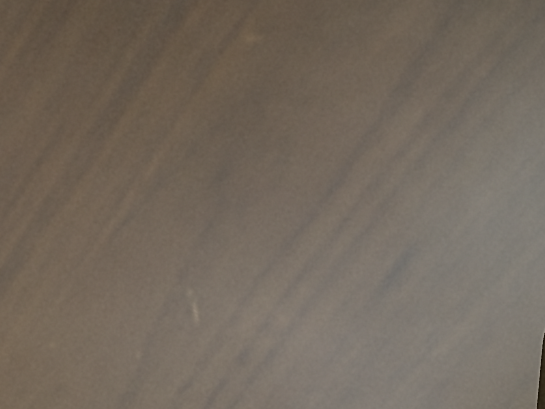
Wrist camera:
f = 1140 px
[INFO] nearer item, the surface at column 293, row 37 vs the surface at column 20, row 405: the surface at column 293, row 37
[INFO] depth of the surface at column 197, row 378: 28 centimeters
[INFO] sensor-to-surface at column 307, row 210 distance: 26 centimeters
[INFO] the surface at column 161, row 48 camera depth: 25 centimeters
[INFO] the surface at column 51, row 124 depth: 26 centimeters
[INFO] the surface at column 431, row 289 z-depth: 26 centimeters
